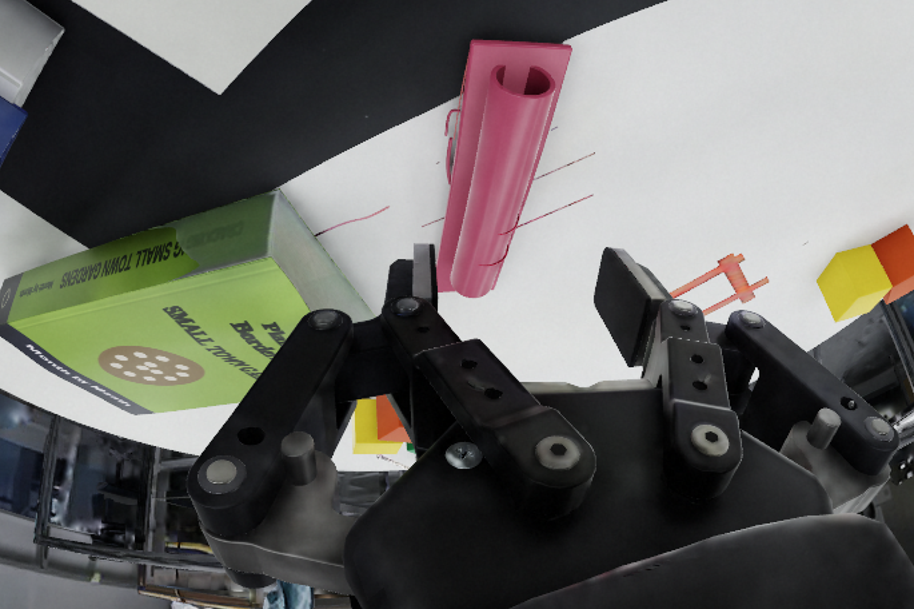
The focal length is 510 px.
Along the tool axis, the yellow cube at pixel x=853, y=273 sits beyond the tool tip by 162 millimeters.
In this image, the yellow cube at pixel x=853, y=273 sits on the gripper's right.
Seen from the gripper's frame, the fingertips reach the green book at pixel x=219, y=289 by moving 135 millimeters to the left, 49 millimeters down and 73 millimeters forward.
